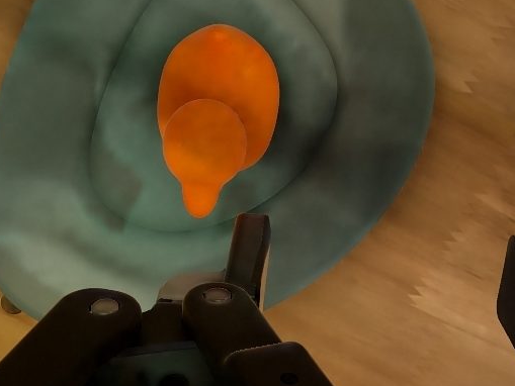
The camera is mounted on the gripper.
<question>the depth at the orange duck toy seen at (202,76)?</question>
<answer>Somewhere near 20.8 cm.</answer>
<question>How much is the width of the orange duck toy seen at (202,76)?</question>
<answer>Roughly 3.6 cm.</answer>
